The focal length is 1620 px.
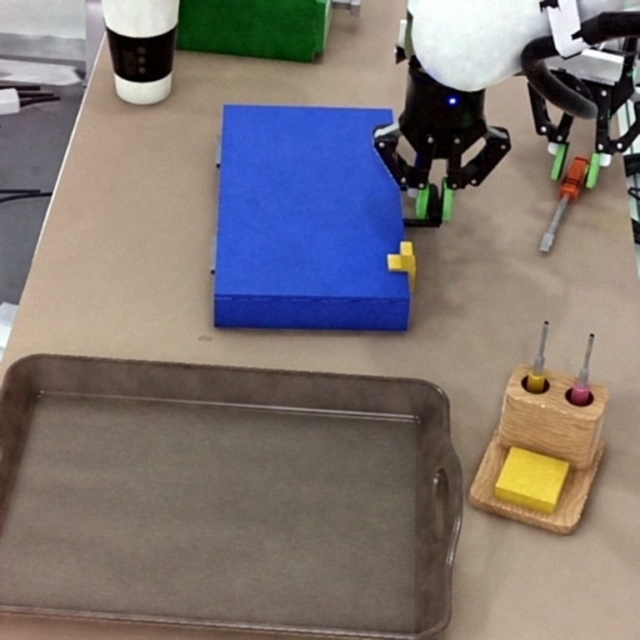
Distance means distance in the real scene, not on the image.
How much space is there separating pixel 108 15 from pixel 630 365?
666mm

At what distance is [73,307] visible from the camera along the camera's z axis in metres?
1.521

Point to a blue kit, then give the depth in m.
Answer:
[346,262], 1.521 m

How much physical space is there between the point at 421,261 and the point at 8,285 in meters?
1.489

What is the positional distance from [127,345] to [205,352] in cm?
7.1

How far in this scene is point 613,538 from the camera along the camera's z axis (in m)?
1.331

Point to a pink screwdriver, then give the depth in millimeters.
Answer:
[582, 385], 1337 millimeters

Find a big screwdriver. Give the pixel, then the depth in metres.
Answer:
[568,182], 1.680 metres

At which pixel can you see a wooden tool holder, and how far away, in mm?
[525,444], 1375 mm

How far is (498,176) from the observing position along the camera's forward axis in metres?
1.710

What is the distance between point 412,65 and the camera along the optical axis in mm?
1451

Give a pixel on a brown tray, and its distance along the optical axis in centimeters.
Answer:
(347,553), 130.0 centimeters

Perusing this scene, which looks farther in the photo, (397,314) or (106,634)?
(397,314)

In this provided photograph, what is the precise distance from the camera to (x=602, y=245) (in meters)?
1.628

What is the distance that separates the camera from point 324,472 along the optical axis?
136.7 cm

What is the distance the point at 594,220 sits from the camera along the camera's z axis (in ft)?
5.442

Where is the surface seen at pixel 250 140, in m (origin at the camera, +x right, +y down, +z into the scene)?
(-0.072, -0.185, 1.666)

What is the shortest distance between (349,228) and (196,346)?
0.195 meters

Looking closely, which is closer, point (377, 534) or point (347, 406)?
point (377, 534)

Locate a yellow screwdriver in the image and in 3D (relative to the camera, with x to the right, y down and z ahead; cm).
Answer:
(532, 387), at (17.8, 5.6, 135.5)

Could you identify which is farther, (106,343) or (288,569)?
(106,343)

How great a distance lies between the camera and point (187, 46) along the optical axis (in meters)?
1.865

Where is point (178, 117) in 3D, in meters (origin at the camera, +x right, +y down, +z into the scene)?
(-0.154, -0.220, 1.767)
